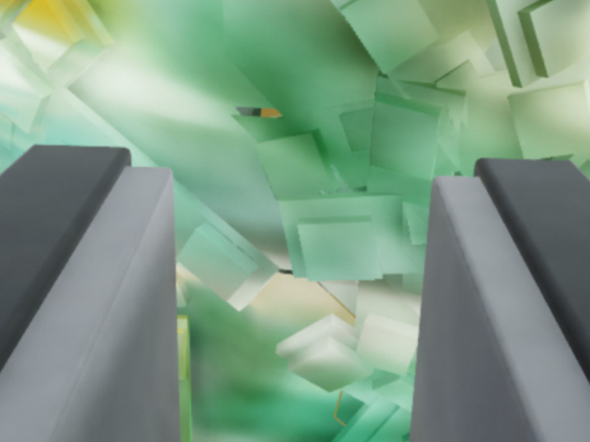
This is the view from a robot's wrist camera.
In this image, the depth of pixel (x=51, y=40) is roughly 4.1 in.
The distance from the camera to pixel (x=584, y=408) is 1.4 in.
Relative to the camera, pixel (x=136, y=10) sits at a depth of 4.1 in.
The camera is separated from pixel (x=444, y=63) by 3.6 in.
The distance separating pixel (x=325, y=131) and pixel (x=444, y=63) is roughly 0.6 in.
The actual distance between pixel (x=51, y=40) and pixel (x=356, y=84) is close to 1.4 in.
The depth of pixel (x=325, y=131) is 4.0 in.
Relative to the camera, pixel (x=371, y=37) sits at a depth of 3.5 in.
